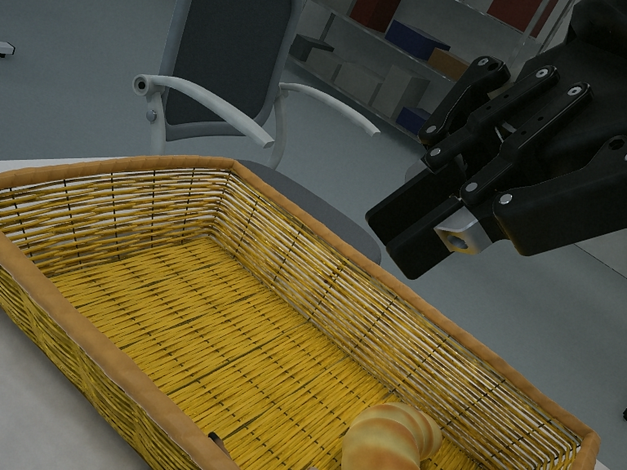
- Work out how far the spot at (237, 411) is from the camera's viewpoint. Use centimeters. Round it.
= 44
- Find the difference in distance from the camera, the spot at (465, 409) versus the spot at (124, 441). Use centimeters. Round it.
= 14
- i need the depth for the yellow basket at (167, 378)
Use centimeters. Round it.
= 44
